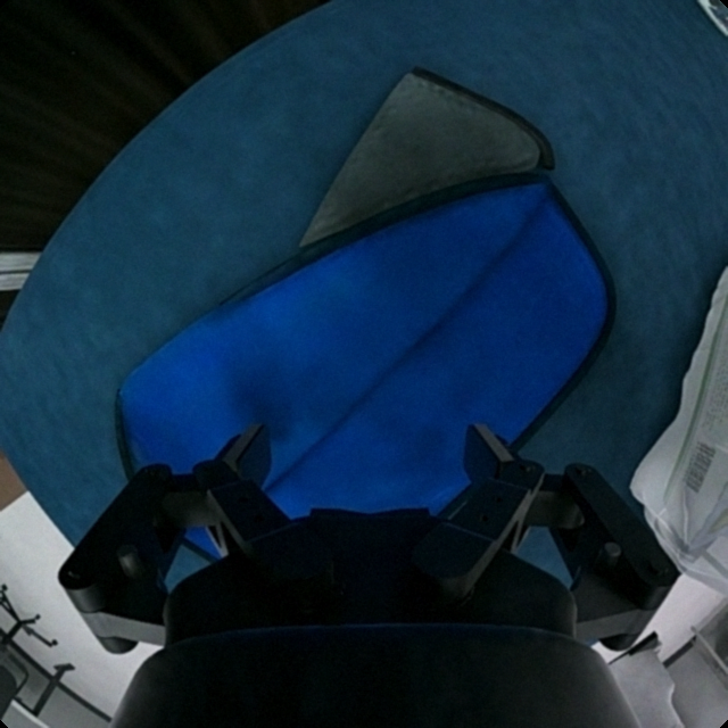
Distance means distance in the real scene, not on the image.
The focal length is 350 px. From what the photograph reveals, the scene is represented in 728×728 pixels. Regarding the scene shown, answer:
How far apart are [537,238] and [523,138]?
2.20 inches

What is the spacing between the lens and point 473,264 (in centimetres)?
15.1

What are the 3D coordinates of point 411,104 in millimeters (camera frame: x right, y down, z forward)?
(23, -128, 139)

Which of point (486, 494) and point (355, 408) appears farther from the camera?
point (355, 408)

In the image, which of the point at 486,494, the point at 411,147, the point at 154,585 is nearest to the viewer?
the point at 154,585

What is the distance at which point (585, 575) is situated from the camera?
0.060 meters

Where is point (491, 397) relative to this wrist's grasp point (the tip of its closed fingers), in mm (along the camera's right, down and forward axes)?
(62, -17, 15)

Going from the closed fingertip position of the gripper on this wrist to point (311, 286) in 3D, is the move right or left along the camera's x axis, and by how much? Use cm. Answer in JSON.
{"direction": "left", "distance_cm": 2.5}

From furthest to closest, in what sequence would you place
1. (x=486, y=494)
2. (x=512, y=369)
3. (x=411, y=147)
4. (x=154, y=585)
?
(x=512, y=369) → (x=411, y=147) → (x=486, y=494) → (x=154, y=585)

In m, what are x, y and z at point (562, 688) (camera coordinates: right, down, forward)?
(0.018, 0.029, 0.018)

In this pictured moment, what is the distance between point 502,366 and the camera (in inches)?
6.45

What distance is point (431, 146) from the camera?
144 millimetres

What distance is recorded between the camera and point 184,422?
0.536 ft

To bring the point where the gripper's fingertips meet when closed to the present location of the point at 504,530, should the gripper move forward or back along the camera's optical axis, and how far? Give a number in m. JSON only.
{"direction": "back", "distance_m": 0.087}

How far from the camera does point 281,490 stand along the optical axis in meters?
0.178

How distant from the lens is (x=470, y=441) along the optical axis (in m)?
0.139

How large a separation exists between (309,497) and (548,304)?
0.160 metres

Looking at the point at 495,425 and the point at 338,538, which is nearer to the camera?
the point at 338,538

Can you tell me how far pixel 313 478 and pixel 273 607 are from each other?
0.412 feet

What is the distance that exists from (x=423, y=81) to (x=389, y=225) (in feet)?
0.278

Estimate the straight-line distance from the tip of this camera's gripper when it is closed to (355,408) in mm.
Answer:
20

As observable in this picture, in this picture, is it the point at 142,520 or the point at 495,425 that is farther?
the point at 495,425

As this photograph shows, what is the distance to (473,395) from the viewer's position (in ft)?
0.547

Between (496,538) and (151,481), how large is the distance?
95 mm

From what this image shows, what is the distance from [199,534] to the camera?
187mm

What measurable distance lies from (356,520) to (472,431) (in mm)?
74

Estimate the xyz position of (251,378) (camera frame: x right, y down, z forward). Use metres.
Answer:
(-0.052, 0.007, 0.158)
